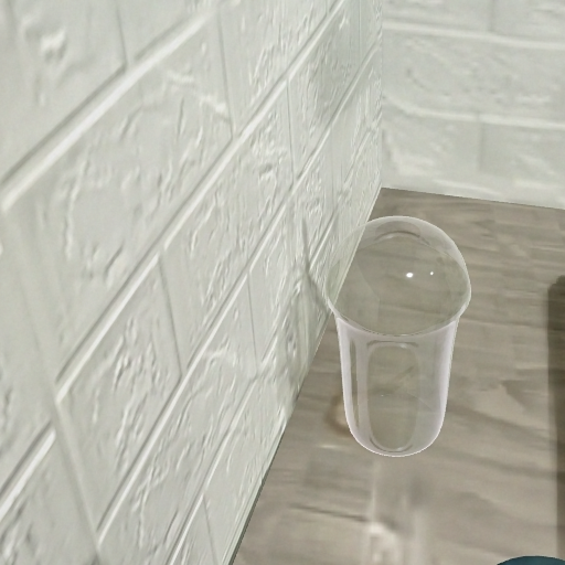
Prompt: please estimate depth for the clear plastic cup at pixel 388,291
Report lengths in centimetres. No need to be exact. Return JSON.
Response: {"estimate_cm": 53}

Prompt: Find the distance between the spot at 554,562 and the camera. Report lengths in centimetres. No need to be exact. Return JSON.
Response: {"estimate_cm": 43}

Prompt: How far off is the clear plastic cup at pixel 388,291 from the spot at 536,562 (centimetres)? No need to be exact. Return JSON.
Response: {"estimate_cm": 17}

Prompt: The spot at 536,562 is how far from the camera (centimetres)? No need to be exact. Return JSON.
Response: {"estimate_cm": 44}

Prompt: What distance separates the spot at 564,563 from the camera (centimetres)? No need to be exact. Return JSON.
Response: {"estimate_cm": 43}

